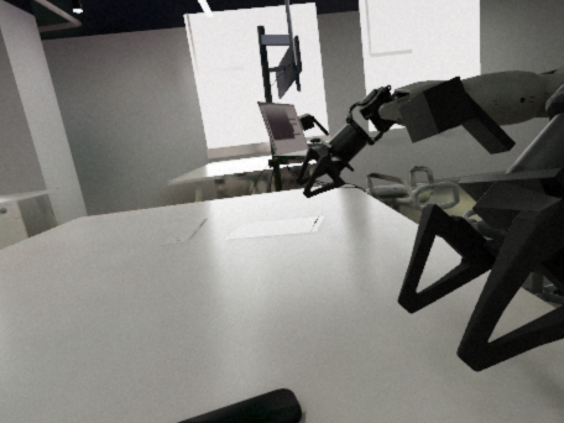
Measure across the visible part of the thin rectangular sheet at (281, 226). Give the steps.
Physical size ≈ 24.3 cm
Edges: (233, 231), (320, 223)
Apparent size = √((320 − 233)² + (231 − 223)²) = 87 px
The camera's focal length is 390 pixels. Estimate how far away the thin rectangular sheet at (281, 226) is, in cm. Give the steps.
Distance from the camera = focal length × physical size ÷ apparent size = 390 × 24.3 ÷ 87 = 108.9 cm
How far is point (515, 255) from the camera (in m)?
0.18
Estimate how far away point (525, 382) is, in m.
0.35
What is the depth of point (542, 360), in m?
0.38
